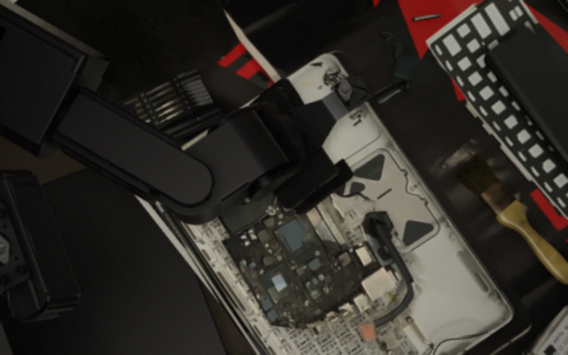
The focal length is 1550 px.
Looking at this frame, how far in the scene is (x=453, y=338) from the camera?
5.023ft

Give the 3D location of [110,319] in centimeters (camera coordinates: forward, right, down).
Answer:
(205.6, -23.0, 18.8)

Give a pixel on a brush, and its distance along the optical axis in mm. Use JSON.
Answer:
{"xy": [490, 191], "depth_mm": 1569}

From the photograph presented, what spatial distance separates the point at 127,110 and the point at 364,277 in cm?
30.4

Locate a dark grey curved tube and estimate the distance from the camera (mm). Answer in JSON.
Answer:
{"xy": [372, 231], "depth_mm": 1556}

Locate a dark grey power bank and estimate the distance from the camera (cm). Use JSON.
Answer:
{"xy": [522, 59], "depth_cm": 159.3}

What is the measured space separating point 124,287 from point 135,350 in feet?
0.279

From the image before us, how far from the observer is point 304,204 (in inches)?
58.68

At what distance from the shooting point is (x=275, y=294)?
153.8cm

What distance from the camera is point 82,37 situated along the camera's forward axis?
161.3 cm

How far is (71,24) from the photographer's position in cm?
161.6

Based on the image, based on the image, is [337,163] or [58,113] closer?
[58,113]

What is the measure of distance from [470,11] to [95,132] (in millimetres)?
458

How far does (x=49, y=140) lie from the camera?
1394mm

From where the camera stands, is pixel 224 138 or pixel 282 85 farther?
pixel 282 85

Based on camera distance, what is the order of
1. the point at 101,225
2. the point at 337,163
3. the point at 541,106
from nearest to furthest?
the point at 337,163 → the point at 541,106 → the point at 101,225

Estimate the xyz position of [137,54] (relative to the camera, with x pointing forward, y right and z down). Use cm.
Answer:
(160.2, -15.2, -12.7)

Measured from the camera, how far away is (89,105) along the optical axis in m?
1.374

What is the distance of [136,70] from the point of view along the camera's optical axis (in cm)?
159.8

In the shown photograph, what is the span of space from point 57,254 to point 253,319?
0.609 meters

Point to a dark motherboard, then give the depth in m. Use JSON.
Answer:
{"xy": [285, 256], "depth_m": 1.546}
